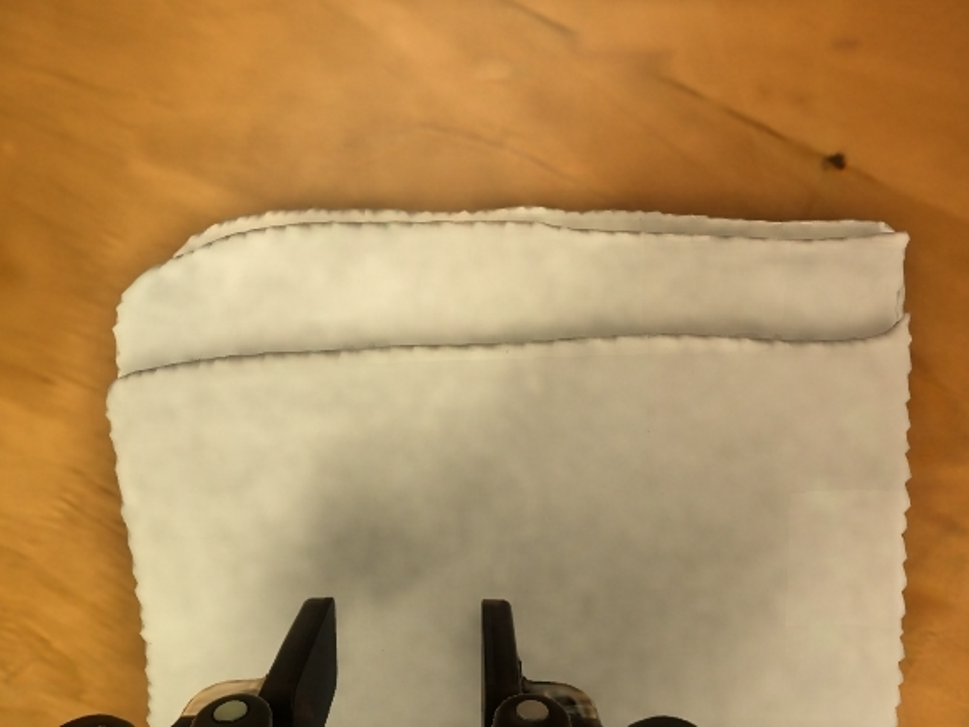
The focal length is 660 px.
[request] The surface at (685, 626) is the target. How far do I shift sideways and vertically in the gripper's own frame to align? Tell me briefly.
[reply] The gripper should go 0.070 m right and 0.011 m down.
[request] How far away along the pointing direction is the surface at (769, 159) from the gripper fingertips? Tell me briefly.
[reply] About 0.038 m, forward only.
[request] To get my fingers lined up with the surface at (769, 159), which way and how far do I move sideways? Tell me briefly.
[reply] It's 0.092 m right.
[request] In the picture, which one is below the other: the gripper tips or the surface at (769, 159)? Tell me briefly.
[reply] The gripper tips appear below the surface at (769, 159) in the picture.
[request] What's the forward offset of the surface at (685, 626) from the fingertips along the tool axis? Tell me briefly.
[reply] Approx. 0.024 m.
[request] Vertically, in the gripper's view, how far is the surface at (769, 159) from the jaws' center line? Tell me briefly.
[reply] Nudge it 0.111 m up.
